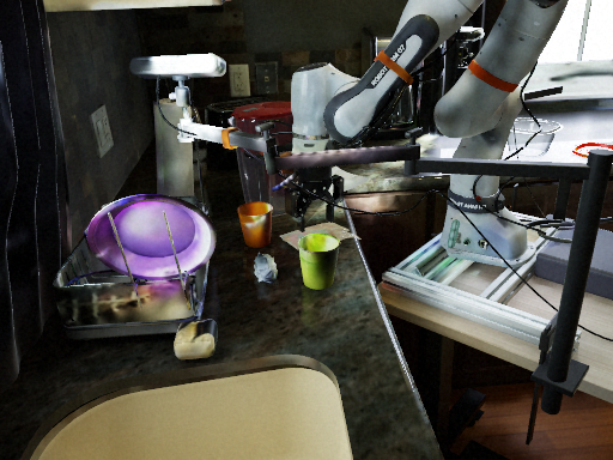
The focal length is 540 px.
the steel dish rack at [129, 307] range from camera: 86 cm.
the yellow green cup at [311, 259]–the orange cup at [254, 231] distance: 22 cm.
closest to lens, the yellow green cup at [311, 259] or the orange cup at [254, 231]: The yellow green cup.
straight-line distance the surface at [600, 112] to the surface at [134, 225]: 205 cm.
deeper of the surface at [608, 338] and the surface at [134, 225]: The surface at [608, 338].
